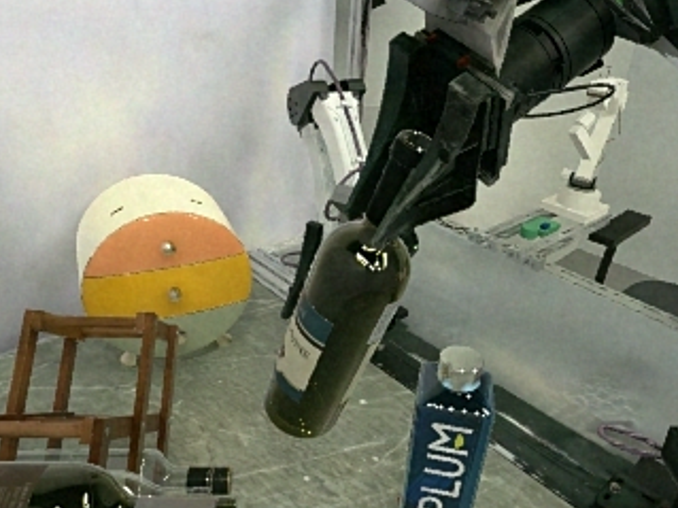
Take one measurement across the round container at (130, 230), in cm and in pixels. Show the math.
True size ≈ 27.5 cm
Edges: (79, 224), (248, 295)
Size in the image = √((248 − 79)² + (295 − 224)²) = 183 px
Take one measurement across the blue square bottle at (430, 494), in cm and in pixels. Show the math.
True size ≈ 5.8 cm
Edges: (402, 490), (473, 501)
Size in the image = √((473 − 402)² + (501 − 490)²) = 72 px
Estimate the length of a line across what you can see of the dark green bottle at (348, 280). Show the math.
True size ≈ 7.1 cm
Edges: (312, 263), (398, 305)
Size in the image = √((398 − 312)² + (305 − 263)²) = 96 px
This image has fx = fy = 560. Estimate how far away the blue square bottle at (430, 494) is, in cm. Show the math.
Depth = focal length × true size / size in the image = 560 × 5.8 / 72 = 45.1 cm
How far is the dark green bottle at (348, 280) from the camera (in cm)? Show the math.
Depth = focal length × true size / size in the image = 560 × 7.1 / 96 = 41.4 cm
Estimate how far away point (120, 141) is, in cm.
93.8
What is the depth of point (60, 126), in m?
0.865
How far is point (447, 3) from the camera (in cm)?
28.4
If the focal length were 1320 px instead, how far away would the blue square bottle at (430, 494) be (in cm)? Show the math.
Depth = focal length × true size / size in the image = 1320 × 5.8 / 72 = 106.3 cm
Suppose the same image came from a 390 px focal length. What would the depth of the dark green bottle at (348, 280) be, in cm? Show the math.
Depth = focal length × true size / size in the image = 390 × 7.1 / 96 = 28.8 cm
